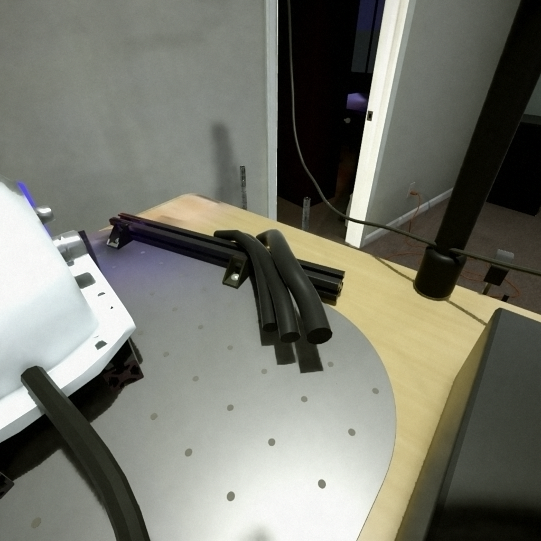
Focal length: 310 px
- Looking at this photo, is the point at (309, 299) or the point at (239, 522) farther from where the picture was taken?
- The point at (309, 299).
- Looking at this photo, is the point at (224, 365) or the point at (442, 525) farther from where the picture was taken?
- The point at (224, 365).
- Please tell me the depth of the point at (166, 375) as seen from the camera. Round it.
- Around 0.26 m.
